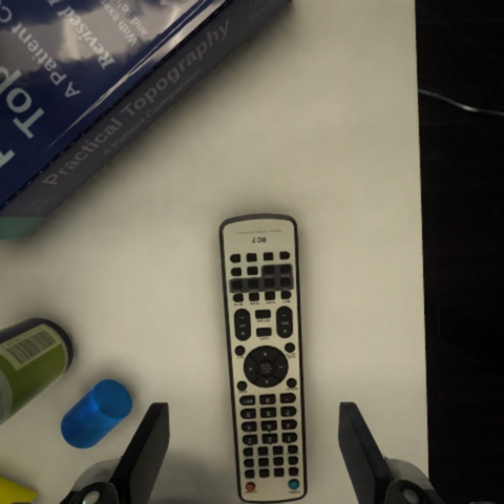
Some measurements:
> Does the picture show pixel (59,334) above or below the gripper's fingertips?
Above
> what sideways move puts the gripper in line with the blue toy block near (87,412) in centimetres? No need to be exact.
Left: 11 centimetres
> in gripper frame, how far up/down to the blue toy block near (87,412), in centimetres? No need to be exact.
Down: 4 centimetres
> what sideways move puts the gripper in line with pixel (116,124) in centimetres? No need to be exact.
Left: 8 centimetres
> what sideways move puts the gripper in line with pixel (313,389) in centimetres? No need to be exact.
Right: 4 centimetres
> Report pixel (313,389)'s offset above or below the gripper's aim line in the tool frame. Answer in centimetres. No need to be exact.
Down: 4 centimetres
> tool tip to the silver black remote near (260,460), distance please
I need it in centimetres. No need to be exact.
9 centimetres
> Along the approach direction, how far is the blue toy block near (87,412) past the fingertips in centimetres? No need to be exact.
4 centimetres
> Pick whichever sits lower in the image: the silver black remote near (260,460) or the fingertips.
The silver black remote near (260,460)
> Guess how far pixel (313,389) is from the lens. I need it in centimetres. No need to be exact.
21 centimetres
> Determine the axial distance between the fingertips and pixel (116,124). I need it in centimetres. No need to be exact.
4 centimetres
